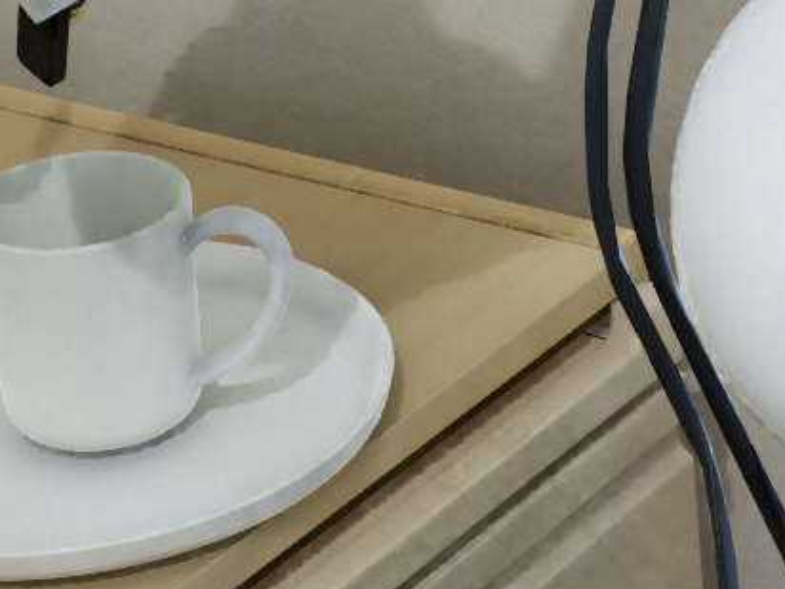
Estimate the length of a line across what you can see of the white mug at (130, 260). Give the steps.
Actual size ~ 11.7 cm
Edges: (103, 150), (172, 426)
Size in the image = sqrt((172 - 103)**2 + (426 - 150)**2) = 284 px
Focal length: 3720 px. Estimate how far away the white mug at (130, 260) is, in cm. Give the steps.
Distance = focal length * actual size / size in the image = 3720 * 11.7 / 284 = 153.3 cm
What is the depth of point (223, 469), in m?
1.47
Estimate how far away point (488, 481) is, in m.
1.53
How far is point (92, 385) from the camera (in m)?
1.46
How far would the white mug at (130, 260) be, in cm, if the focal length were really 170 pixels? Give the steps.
Distance = focal length * actual size / size in the image = 170 * 11.7 / 284 = 7.0 cm
